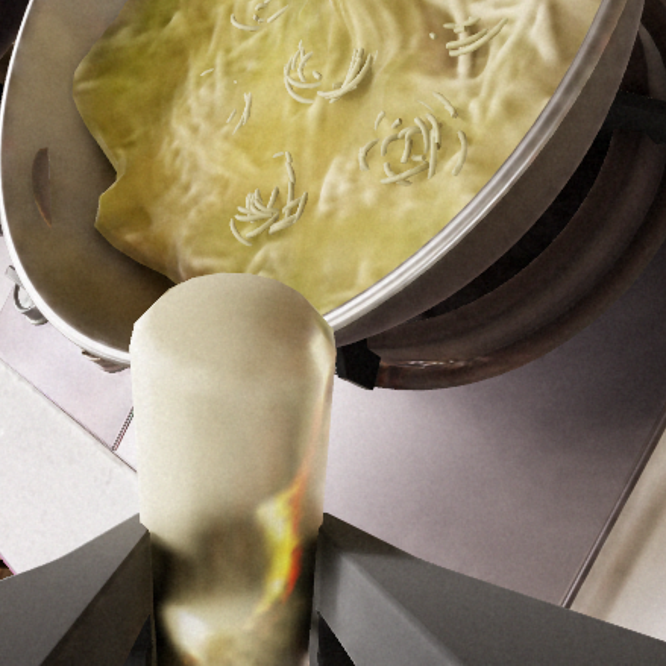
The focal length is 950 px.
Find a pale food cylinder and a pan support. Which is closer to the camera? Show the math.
Pale food cylinder: pixel (241, 373), depth ≈ 9.1 cm
Pan support: pixel (633, 111), depth ≈ 37.5 cm
Comparison: 9.1 < 37.5
Closer: pale food cylinder
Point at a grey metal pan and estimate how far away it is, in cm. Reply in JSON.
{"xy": [126, 126], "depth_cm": 46.8}
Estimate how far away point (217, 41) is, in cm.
45.7
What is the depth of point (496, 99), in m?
0.348
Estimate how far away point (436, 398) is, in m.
0.443
